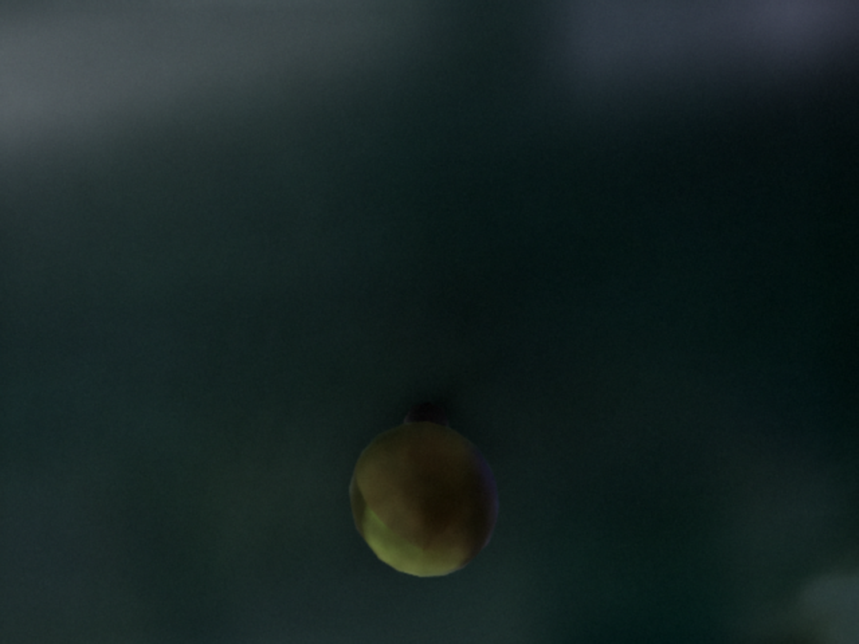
The small yellow ball measures 2.0 centimetres across.
The depth of the small yellow ball is 11.2 centimetres.
